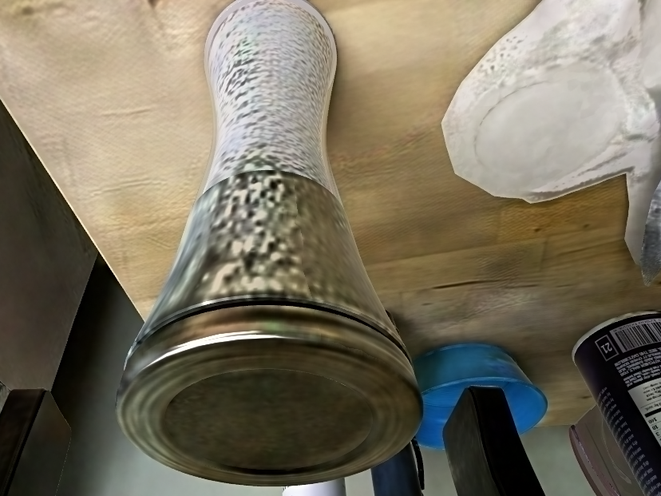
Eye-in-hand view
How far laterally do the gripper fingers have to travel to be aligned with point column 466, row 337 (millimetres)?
163 millimetres to the right.
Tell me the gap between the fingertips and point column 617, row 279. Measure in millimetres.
Roughly 334 millimetres.
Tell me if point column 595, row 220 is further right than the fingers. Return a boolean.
True
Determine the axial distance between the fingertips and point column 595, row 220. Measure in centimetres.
Roughly 17 centimetres.
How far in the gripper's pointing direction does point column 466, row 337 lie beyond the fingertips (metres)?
Roughly 0.17 metres.
